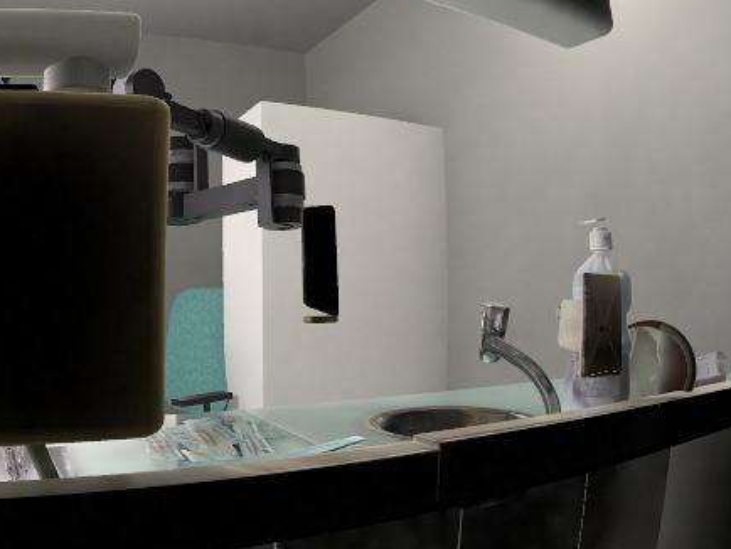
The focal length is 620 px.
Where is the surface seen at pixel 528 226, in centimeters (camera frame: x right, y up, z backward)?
(59.7, 18.0, -221.9)

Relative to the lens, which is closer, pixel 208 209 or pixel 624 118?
pixel 208 209

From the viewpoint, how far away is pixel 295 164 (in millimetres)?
1087

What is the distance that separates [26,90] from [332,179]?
1.963 m

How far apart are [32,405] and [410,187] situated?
2.239 metres

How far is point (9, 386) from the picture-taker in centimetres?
37.3

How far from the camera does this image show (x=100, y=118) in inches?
16.35

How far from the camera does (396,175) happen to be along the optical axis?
2503 mm

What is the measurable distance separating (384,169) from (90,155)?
210.8 cm

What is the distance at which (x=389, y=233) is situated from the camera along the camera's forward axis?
247.3 centimetres

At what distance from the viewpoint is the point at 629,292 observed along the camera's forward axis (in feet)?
2.593

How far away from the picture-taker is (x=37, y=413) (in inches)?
15.07

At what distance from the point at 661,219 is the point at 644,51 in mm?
528

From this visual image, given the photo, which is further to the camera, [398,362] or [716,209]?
[398,362]

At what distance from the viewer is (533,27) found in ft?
2.456

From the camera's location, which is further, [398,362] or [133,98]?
[398,362]

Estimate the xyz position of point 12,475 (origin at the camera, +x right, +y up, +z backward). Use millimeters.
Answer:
(-371, -211, -553)
